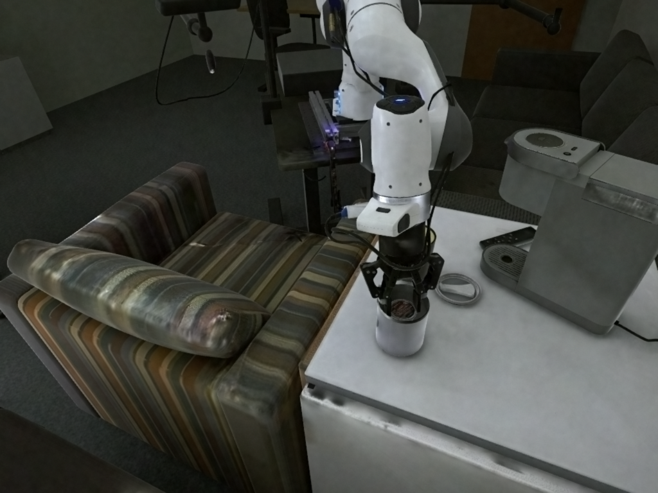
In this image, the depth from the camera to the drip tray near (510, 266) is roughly 86.4 cm.
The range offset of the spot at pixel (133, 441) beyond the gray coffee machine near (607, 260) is 65.4 cm.
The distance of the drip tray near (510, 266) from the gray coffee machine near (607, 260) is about 20.7 cm.
